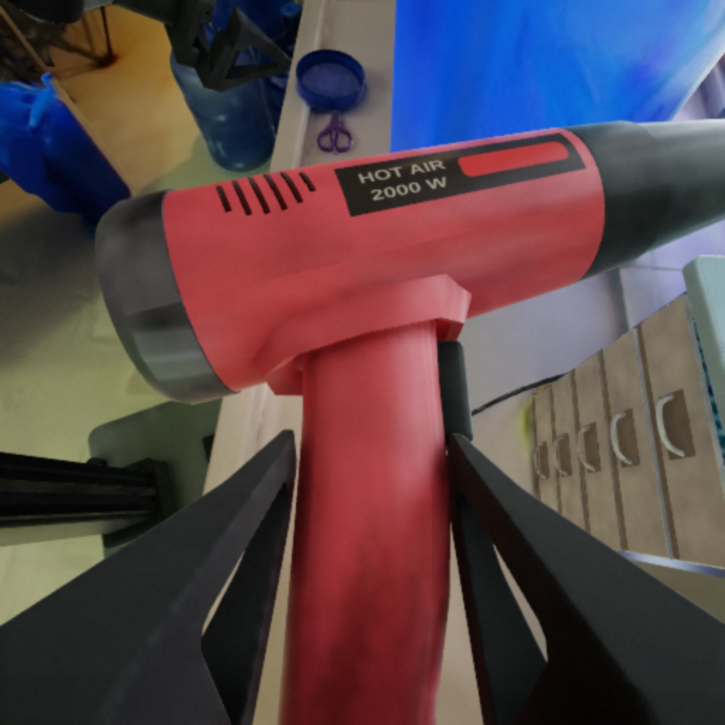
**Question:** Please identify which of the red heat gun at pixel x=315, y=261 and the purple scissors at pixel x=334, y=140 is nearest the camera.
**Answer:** red heat gun

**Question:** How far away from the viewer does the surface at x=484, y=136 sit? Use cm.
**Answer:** 38.1

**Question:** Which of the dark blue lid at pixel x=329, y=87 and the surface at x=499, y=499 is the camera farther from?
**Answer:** dark blue lid at pixel x=329, y=87

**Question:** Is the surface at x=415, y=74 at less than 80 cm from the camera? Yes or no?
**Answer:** Yes.

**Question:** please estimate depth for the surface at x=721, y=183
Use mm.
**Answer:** 139

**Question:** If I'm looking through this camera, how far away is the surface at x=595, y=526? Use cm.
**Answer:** 33.7

